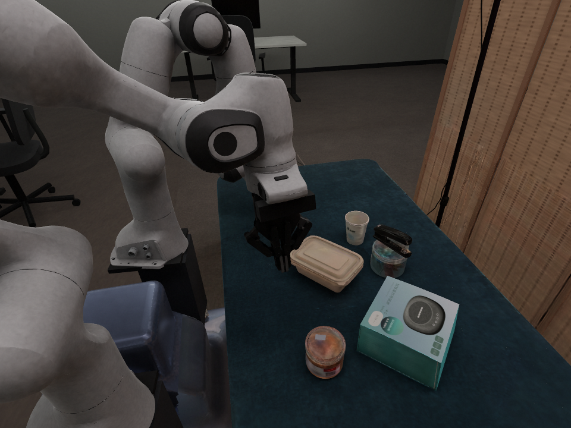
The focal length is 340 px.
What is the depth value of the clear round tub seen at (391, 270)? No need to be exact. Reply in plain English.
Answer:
The image puts the clear round tub seen at (391, 270) at a depth of 35 inches.
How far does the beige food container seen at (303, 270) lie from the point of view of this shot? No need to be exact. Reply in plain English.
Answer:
The distance between the camera and the beige food container seen at (303, 270) comes out to 36 inches.
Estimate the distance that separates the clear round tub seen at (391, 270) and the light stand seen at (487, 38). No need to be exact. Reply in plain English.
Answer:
The 3D distance between the clear round tub seen at (391, 270) and the light stand seen at (487, 38) comes to 34 inches.
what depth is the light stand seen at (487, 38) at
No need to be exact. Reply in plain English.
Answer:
The depth of the light stand seen at (487, 38) is 44 inches.
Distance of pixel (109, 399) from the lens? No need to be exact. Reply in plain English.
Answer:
The estimated depth of pixel (109, 399) from the camera is 21 inches.
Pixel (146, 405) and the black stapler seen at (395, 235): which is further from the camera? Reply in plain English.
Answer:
Given pixel (146, 405) and the black stapler seen at (395, 235), the farther one from the lens is the black stapler seen at (395, 235).
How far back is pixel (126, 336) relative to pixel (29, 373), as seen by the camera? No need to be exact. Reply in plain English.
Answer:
Pixel (126, 336) sits deeper in the scene than pixel (29, 373), by 16 inches.
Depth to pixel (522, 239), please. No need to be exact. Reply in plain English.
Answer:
From the lens, pixel (522, 239) is about 56 inches away.
